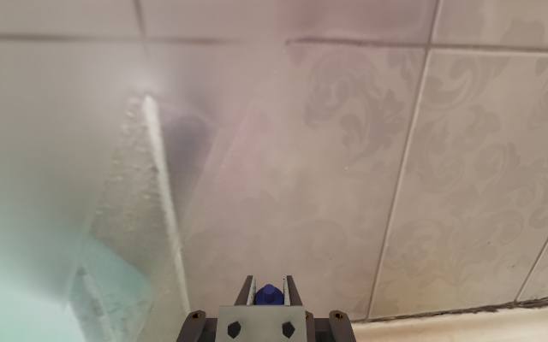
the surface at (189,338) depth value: 9.9 cm
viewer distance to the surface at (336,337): 10.2 cm
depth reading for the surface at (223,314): 6.1 cm
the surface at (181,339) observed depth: 9.9 cm
